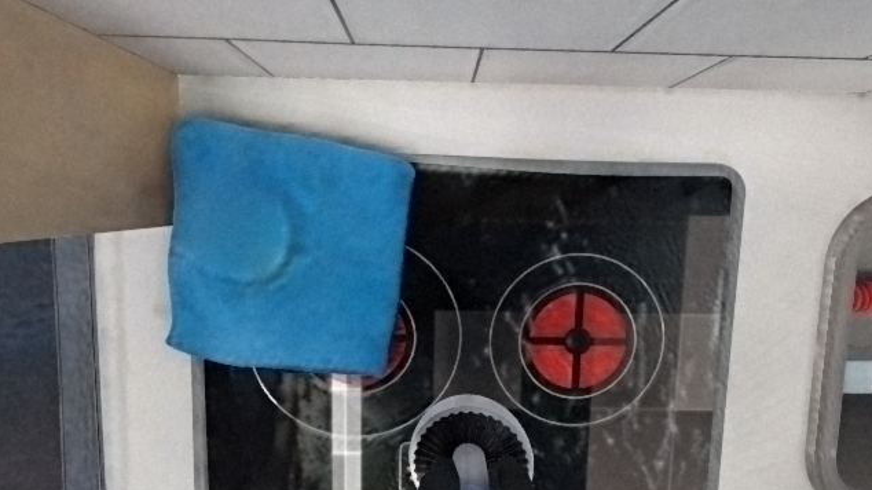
[request] How much reach is still needed along the approach axis to get level with the blue cloth at [246, 200]?
[reply] 6.5 cm.
[request] How far is the blue cloth at [246, 200] displaced sideways from the gripper fingers?
[reply] Left 9.9 cm.
